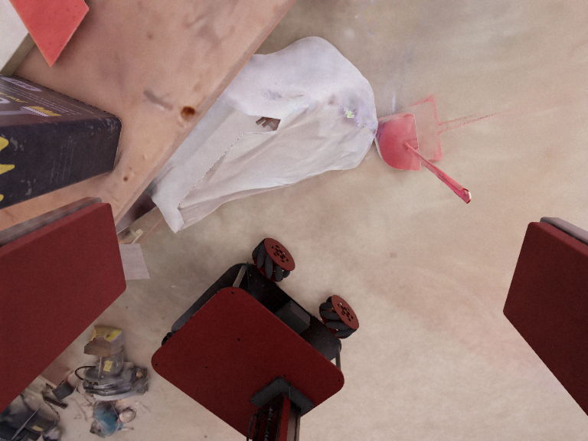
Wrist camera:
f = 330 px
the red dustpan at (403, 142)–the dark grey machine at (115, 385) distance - 170 centimetres.
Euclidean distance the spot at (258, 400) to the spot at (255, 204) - 77 centimetres.
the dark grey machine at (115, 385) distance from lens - 160 centimetres.
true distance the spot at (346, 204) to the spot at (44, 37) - 108 centimetres.
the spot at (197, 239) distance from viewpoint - 144 centimetres.
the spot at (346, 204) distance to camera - 133 centimetres.
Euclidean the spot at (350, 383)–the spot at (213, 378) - 75 centimetres.
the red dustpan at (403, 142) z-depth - 110 centimetres.
